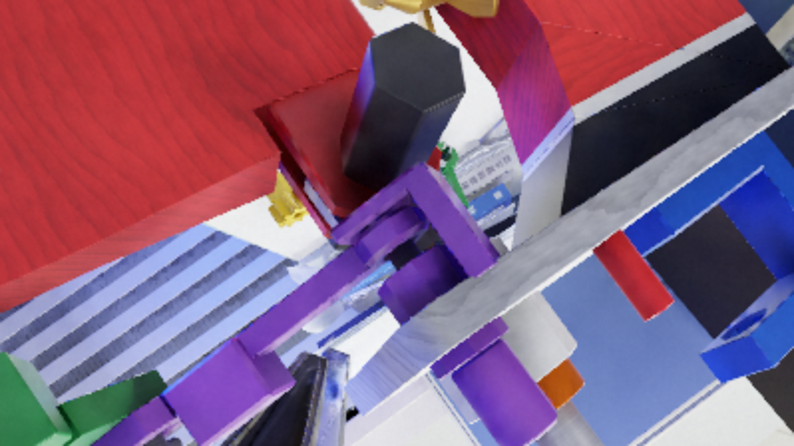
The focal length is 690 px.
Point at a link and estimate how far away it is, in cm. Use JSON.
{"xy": [241, 365], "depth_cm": 15.6}
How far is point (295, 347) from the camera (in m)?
1.05
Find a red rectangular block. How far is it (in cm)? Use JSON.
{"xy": [150, 130], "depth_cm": 16.2}
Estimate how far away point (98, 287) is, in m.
1.08
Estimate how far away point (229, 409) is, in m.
0.16
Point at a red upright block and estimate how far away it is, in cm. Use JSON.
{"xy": [655, 68], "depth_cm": 21.8}
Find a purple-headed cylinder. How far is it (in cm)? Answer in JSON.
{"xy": [494, 381], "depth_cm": 14.6}
